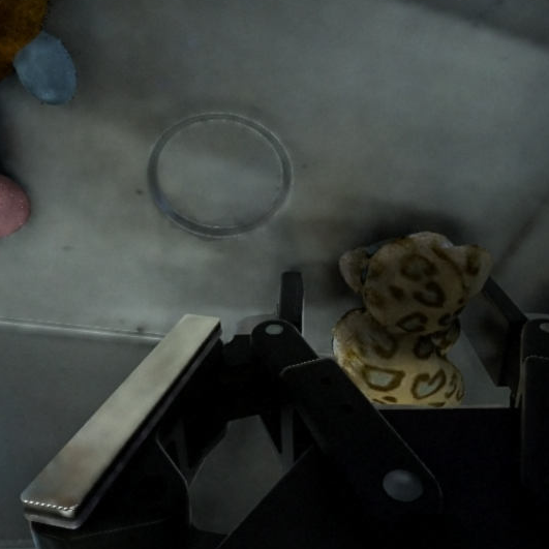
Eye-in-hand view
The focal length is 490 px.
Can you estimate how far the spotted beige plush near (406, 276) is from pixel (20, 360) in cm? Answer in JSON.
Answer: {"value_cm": 12.8}
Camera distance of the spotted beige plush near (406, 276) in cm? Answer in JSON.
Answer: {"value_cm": 13.9}
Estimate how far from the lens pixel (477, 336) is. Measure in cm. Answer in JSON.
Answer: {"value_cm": 15.4}
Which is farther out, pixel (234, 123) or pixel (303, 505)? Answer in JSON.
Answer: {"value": "pixel (234, 123)"}
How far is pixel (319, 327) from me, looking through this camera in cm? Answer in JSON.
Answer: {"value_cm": 19.0}
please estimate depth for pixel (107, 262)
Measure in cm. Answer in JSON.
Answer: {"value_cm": 15.9}
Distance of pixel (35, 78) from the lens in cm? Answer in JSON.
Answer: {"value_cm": 9.4}
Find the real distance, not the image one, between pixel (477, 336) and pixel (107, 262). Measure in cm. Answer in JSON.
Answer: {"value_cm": 12.0}
